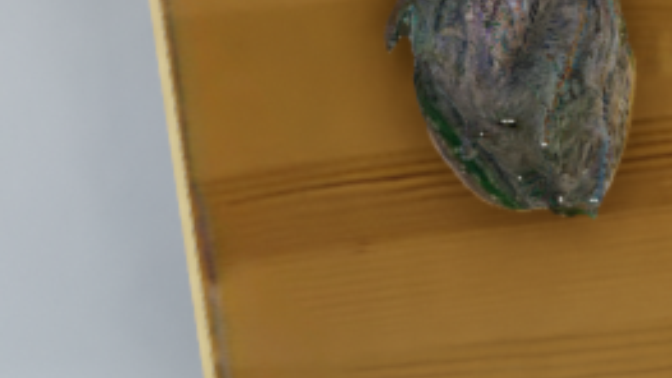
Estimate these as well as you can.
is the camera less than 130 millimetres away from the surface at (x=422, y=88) No.
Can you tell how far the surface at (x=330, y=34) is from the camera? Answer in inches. Approximately 12.7 inches.
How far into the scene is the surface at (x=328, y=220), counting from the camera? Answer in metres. Approximately 0.328 metres.
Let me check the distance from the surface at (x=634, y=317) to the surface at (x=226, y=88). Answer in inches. Approximately 4.2 inches.
